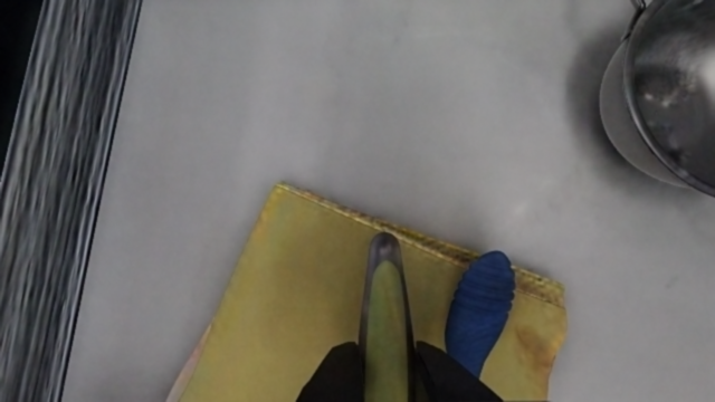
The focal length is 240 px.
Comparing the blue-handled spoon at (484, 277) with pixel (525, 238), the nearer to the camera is the blue-handled spoon at (484, 277).
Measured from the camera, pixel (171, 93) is 12 cm away.
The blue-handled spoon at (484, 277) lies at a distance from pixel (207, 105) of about 15 cm.
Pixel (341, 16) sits 13 cm from the camera.
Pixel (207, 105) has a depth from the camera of 12 cm.
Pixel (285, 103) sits 12 cm from the camera.
